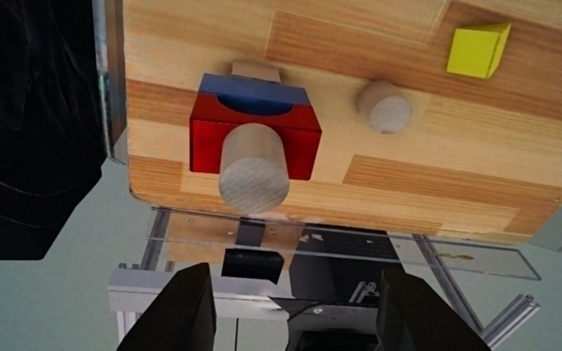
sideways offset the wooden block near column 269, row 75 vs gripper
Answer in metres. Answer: 0.013 left
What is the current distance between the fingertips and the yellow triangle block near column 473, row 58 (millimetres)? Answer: 198
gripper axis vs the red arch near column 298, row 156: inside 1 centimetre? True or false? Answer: false
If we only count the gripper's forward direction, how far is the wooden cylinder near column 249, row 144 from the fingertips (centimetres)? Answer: 4.1
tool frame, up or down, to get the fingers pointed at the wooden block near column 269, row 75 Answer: up
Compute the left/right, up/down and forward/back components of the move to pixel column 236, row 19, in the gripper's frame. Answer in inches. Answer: 1.3 left, 3.4 up, 5.5 forward
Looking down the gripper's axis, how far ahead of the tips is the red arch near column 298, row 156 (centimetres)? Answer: 6.6
